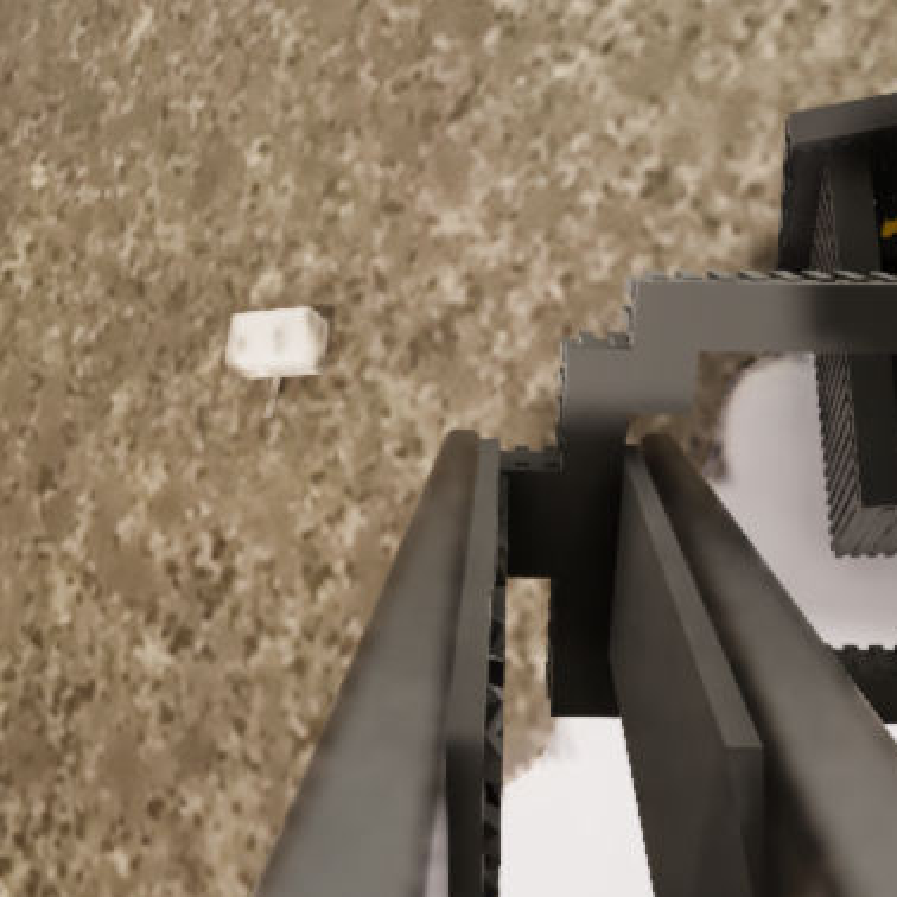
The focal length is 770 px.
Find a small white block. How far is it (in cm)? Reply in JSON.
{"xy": [264, 338], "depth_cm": 21.0}
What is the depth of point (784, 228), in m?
0.161
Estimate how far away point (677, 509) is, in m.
0.068
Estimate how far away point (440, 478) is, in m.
0.073
